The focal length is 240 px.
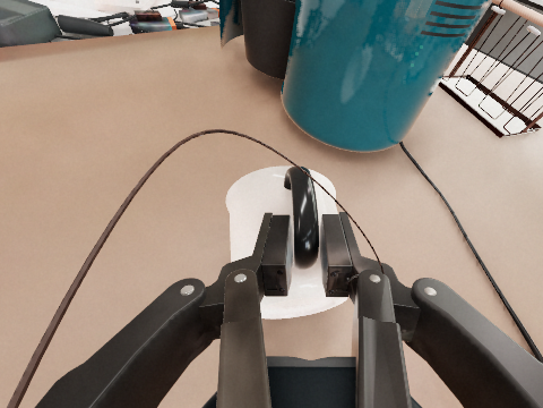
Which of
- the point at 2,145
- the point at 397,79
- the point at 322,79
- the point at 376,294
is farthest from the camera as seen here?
the point at 2,145

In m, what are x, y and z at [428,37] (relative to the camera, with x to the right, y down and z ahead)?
(0.162, -0.170, 0.232)

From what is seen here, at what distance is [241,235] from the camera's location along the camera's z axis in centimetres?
17.4

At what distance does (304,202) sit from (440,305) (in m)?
0.07

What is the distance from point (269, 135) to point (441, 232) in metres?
0.28

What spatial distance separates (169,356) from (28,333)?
0.21 m

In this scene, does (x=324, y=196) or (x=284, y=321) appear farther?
(x=284, y=321)

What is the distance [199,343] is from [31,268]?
0.784 ft

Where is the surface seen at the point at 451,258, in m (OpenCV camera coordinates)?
(0.228, 0.069, 0.282)

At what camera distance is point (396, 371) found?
0.06m

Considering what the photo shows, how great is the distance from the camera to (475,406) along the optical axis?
6.7 cm

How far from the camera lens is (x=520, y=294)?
0.26m

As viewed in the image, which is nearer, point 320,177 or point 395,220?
point 320,177

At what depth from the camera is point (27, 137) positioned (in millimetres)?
337

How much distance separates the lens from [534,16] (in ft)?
1.33

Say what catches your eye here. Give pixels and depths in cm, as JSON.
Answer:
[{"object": "cup rack", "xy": [480, 107], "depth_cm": 50.2}, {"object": "power cord", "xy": [531, 343], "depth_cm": 22.5}]

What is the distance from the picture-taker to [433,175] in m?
0.37

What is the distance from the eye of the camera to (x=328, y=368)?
6.6cm
